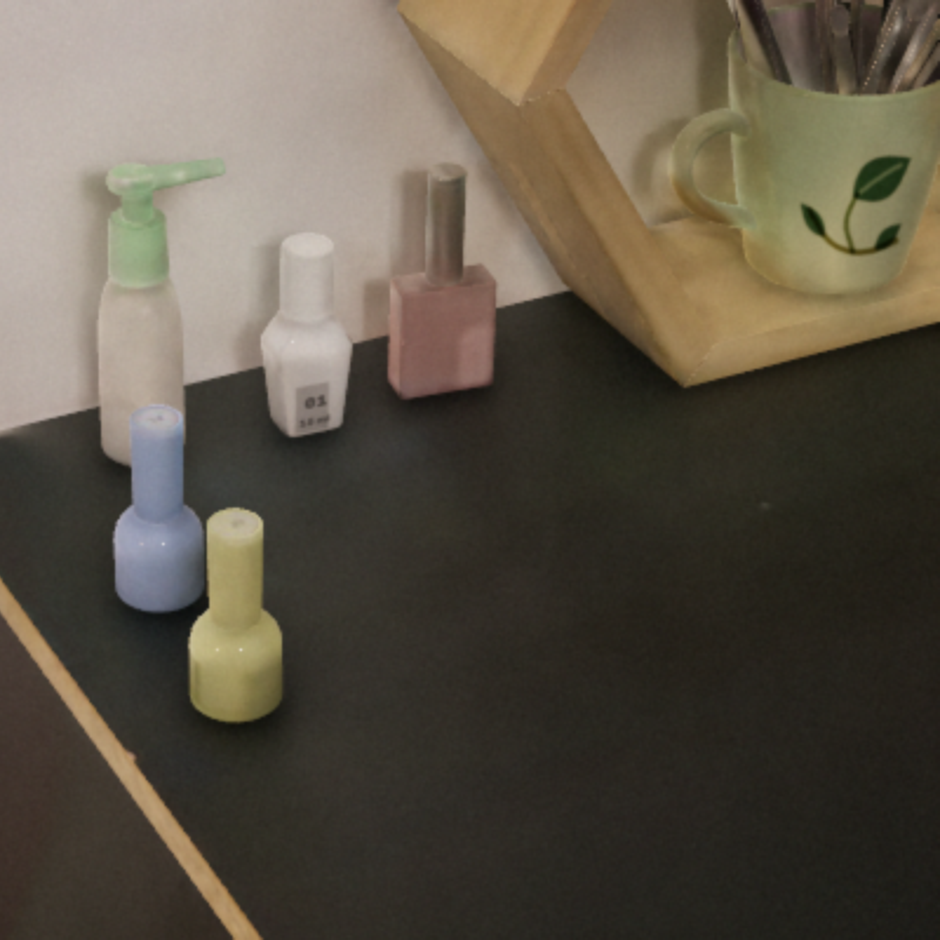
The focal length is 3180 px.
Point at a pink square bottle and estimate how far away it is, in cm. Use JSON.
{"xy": [435, 344], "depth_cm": 118.1}
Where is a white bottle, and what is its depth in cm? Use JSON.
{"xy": [299, 393], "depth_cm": 115.9}
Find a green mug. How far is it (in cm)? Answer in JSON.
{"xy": [809, 212], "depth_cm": 119.6}
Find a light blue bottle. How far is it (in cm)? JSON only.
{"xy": [151, 560], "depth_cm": 106.3}
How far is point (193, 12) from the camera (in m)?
1.14
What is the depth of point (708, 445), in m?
1.16
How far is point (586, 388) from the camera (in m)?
1.20
